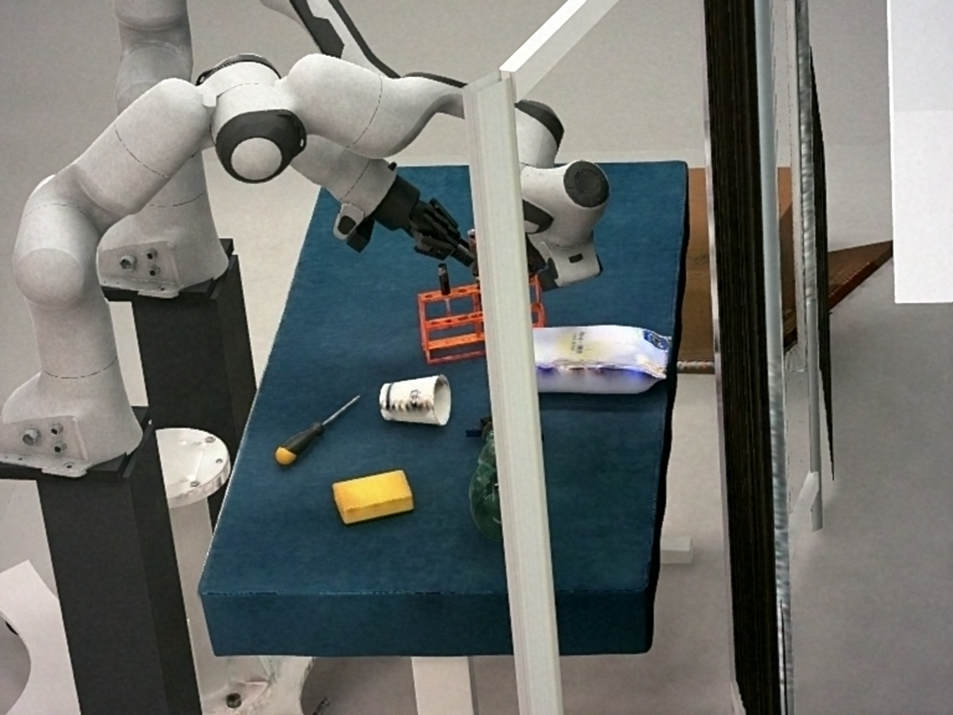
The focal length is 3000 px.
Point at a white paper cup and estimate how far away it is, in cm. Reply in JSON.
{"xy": [428, 409], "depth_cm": 426.9}
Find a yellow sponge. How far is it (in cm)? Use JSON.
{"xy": [377, 493], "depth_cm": 411.6}
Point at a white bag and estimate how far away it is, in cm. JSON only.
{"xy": [613, 370], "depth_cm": 430.6}
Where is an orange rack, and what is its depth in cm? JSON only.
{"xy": [482, 335], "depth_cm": 450.5}
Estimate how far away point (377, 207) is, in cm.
435.9
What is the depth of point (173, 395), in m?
4.79
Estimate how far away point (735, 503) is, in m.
4.45
